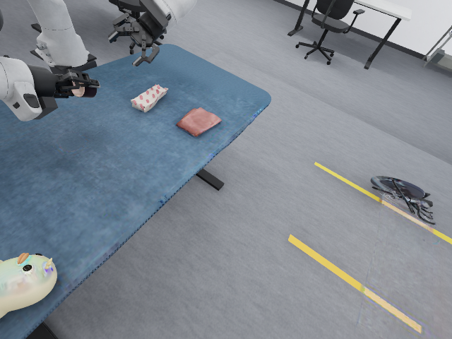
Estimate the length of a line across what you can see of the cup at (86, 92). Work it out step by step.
True size: about 6.6 cm
Opposite edges: (72, 92), (96, 92)
Apparent size = 96 - 72 = 24 px
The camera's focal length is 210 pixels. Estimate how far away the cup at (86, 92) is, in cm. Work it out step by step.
Depth = focal length * true size / apparent size = 210 * 6.6 / 24 = 57.8 cm
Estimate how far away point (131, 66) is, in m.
1.013
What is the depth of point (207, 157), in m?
0.751
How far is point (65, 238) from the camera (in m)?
0.517
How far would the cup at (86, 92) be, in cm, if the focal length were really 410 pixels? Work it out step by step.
Depth = focal length * true size / apparent size = 410 * 6.6 / 24 = 112.8 cm
